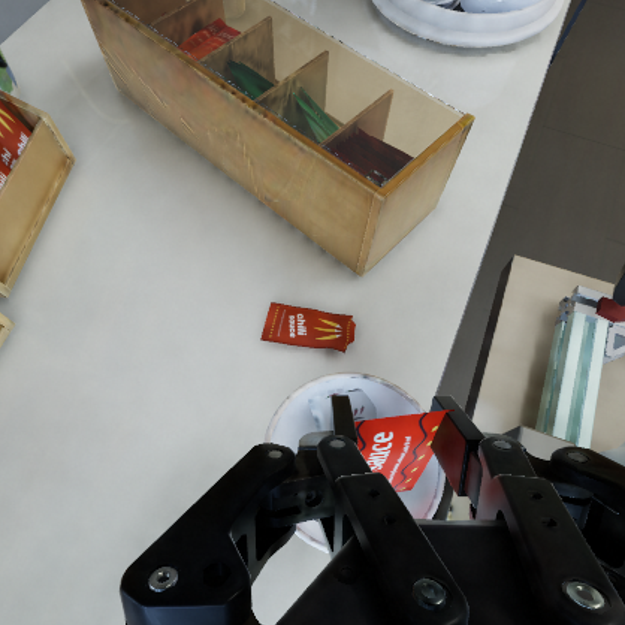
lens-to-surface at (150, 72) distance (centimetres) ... 40.6
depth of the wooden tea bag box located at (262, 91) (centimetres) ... 34.4
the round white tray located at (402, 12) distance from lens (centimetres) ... 53.9
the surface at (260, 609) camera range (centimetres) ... 24.9
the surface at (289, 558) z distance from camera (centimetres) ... 26.5
